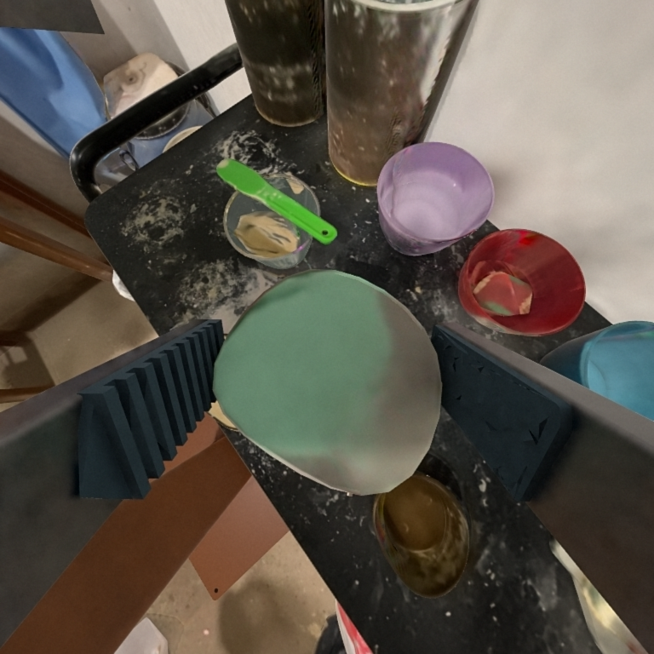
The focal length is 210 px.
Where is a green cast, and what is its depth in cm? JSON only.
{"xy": [311, 370], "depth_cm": 6.4}
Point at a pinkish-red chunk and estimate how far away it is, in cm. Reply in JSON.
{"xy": [501, 294], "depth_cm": 21.3}
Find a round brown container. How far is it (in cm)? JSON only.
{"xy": [422, 519], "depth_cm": 20.3}
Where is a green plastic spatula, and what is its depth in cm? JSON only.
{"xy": [261, 189], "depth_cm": 21.6}
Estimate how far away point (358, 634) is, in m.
0.362
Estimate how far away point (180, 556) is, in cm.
33.4
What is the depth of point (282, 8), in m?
0.205
